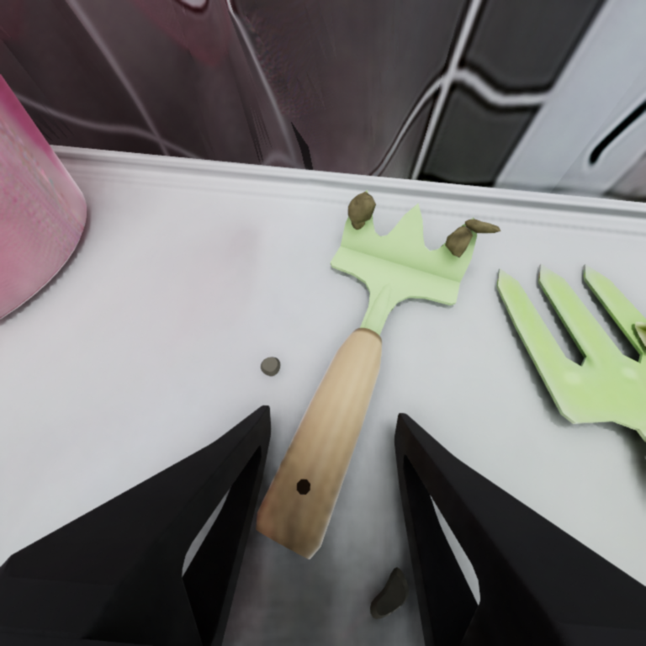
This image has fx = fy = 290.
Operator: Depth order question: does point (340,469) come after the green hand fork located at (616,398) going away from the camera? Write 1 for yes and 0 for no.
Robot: 0
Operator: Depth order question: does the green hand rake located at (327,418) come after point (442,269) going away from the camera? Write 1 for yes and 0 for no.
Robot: 0
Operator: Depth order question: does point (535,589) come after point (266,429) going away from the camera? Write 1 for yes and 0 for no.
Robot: 0
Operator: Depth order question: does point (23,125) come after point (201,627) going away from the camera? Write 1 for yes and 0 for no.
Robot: 1
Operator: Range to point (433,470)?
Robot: About 73mm
